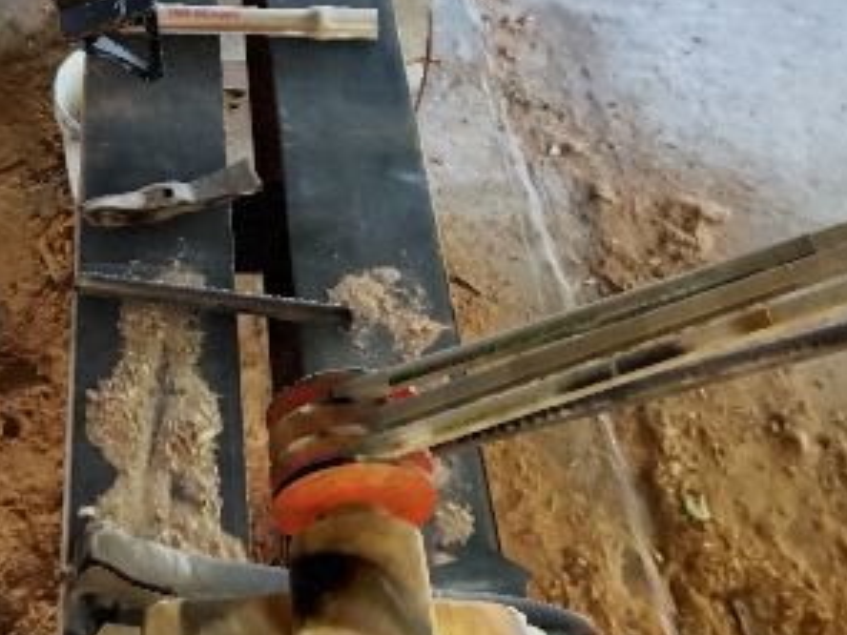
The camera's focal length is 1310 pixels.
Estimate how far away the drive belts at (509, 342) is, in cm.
64.7
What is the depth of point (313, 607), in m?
0.65
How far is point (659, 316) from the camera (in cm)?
63.6
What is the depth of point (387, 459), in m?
0.67
